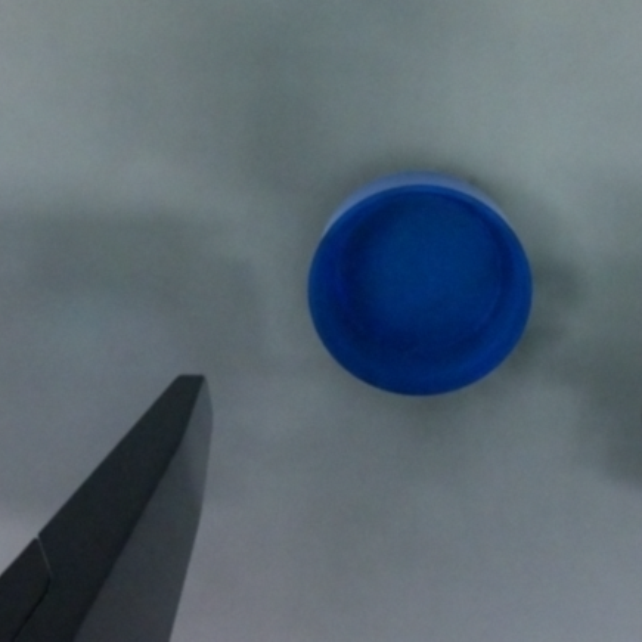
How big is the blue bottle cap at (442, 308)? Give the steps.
Real size ≈ 4.0 cm
Endpoints: (339, 205), (498, 365)
Apparent size = √((498 - 339)² + (365 - 205)²) = 226 px
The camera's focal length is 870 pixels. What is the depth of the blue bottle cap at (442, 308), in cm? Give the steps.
Depth = focal length · real size / apparent size = 870 · 4.0 / 226 = 15.4 cm
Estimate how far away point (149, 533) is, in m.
0.108
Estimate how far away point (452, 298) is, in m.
0.166
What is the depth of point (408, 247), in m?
0.163
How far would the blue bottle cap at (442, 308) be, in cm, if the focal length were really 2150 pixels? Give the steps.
Depth = focal length · real size / apparent size = 2150 · 4.0 / 226 = 38.1 cm
